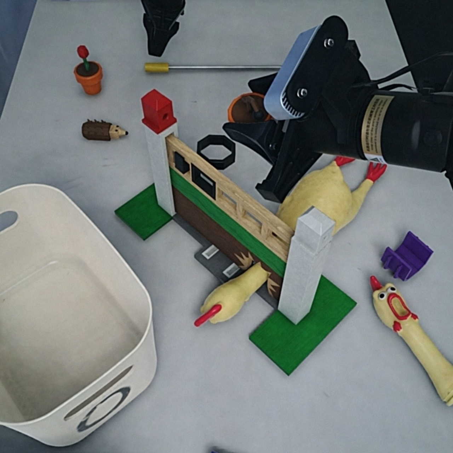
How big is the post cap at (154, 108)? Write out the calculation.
True size ~ 4.6 cm
Edges: (145, 94), (167, 127)
Size in the image = sqrt((167 - 145)**2 + (127 - 94)**2) = 40 px
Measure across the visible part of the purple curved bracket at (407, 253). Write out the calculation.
True size ~ 5.3 cm
Edges: (392, 271), (420, 240)
Size in the image = sqrt((420 - 392)**2 + (271 - 240)**2) = 42 px
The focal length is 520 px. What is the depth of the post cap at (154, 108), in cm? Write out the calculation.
Depth = focal length * true size / size in the image = 520 * 4.6 / 40 = 59.8 cm
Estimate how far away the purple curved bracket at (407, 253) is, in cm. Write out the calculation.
Depth = focal length * true size / size in the image = 520 * 5.3 / 42 = 65.6 cm
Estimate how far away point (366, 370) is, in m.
0.61
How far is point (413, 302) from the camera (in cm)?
66.0
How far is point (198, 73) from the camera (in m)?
0.91
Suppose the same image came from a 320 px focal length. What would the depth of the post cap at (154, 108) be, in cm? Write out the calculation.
Depth = focal length * true size / size in the image = 320 * 4.6 / 40 = 36.8 cm
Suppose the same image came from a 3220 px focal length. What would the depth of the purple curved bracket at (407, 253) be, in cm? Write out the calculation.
Depth = focal length * true size / size in the image = 3220 * 5.3 / 42 = 406.3 cm
